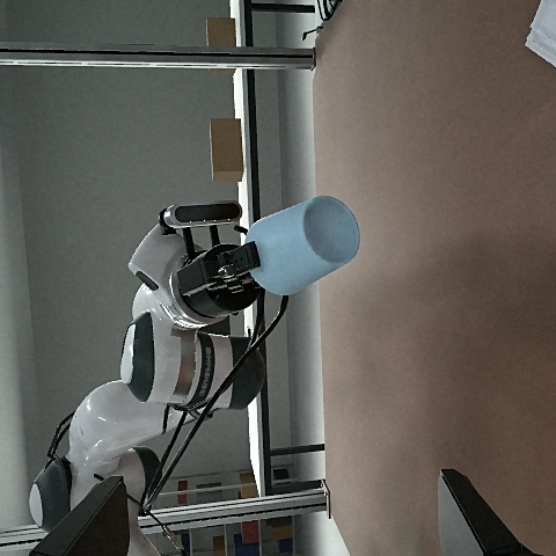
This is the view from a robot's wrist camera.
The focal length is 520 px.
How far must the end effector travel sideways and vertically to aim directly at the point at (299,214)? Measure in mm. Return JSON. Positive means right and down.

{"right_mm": 0, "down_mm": -90}

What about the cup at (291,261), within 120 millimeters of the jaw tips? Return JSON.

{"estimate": false}

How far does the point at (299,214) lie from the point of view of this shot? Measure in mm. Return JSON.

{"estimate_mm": 404}

